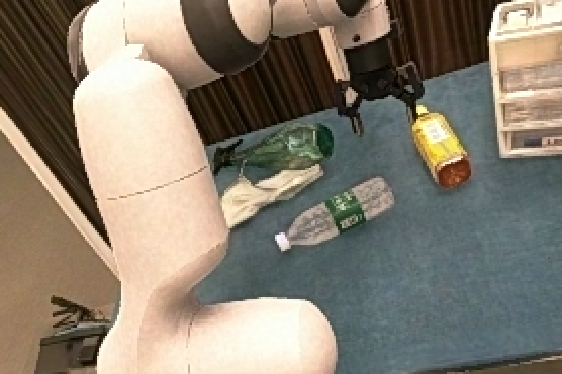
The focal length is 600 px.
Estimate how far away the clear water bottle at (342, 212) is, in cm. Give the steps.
Actual size ≈ 20.8 cm
Edge pixels: (287, 241), (389, 189)
Size in the image = √((389 - 287)² + (241 - 189)²) = 114 px
Depth = focal length · actual size / size in the image = 600 · 20.8 / 114 = 109.5 cm
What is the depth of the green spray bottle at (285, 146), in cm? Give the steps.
Actual size ≈ 18.8 cm
Edge pixels: (248, 146), (333, 146)
Size in the image = 333 - 248 = 85 px
Depth = focal length · actual size / size in the image = 600 · 18.8 / 85 = 132.7 cm
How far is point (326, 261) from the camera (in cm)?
111.0
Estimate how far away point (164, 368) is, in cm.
57.9
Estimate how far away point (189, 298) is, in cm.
61.5
